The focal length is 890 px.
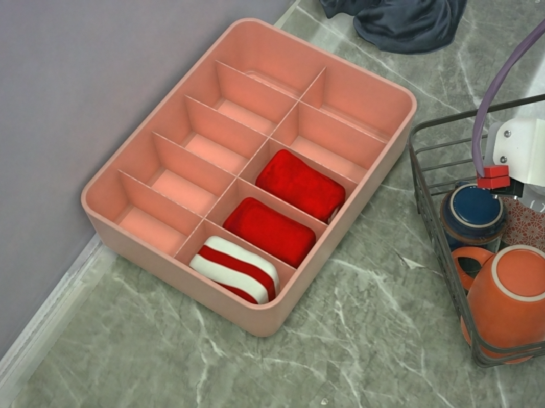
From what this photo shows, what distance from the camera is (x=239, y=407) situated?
0.852 m

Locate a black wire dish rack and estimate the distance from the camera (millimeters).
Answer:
(470, 326), 805 millimeters

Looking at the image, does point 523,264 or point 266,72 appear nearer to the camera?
point 523,264

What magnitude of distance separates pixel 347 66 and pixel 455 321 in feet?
0.979

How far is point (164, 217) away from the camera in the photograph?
94.4cm

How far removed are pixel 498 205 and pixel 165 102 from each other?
36.2 centimetres

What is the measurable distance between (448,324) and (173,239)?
30.0 cm

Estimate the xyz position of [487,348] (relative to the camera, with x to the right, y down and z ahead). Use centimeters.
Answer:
(18.4, 12.4, 76.1)

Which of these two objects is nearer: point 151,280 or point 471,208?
point 471,208

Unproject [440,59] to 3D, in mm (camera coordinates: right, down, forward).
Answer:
(204, -176, 1078)

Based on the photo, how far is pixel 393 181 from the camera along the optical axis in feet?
3.235

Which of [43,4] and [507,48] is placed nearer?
[43,4]

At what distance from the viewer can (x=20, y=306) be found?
888 mm

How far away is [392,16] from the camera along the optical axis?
3.528 ft

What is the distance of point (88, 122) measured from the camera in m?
0.842

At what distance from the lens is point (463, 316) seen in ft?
2.755

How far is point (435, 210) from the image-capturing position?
827 mm

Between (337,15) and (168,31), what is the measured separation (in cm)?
29.2
